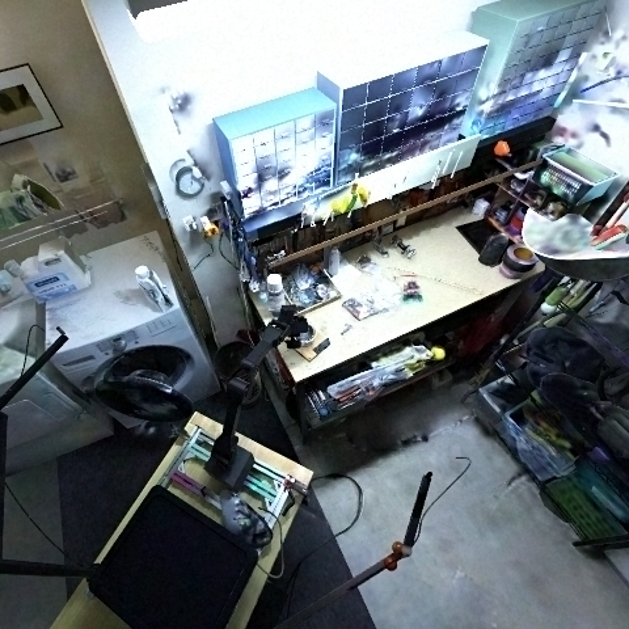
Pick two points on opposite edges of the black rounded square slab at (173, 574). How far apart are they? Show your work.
Real size ≈ 47.0 cm
Edges: (118, 537), (233, 614)
Size in the image = √((233 − 118)² + (614 − 537)²) = 138 px
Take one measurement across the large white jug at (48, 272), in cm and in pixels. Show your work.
Real size ≈ 25.6 cm
Edges: (38, 253), (60, 296)
Size in the image = √((60 − 38)² + (296 − 253)²) = 48 px
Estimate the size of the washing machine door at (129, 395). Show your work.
Real size ≈ 49.8 cm
Edges: (96, 395), (187, 395)
Size in the image = 187 − 96 = 91 px
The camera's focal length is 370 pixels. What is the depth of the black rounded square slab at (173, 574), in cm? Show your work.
Depth = focal length × real size / size in the image = 370 × 47.0 / 138 = 126.0 cm
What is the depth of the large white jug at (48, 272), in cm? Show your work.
Depth = focal length × real size / size in the image = 370 × 25.6 / 48 = 197.3 cm
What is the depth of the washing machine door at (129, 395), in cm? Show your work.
Depth = focal length × real size / size in the image = 370 × 49.8 / 91 = 202.5 cm
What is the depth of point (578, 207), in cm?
166.9
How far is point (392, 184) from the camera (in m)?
1.45
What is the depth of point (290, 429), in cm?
243.3
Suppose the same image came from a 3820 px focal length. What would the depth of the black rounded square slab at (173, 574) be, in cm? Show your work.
Depth = focal length × real size / size in the image = 3820 × 47.0 / 138 = 1301.0 cm
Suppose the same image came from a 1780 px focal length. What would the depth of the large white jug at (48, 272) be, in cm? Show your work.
Depth = focal length × real size / size in the image = 1780 × 25.6 / 48 = 949.3 cm
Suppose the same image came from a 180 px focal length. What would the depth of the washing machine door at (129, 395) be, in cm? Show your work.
Depth = focal length × real size / size in the image = 180 × 49.8 / 91 = 98.5 cm
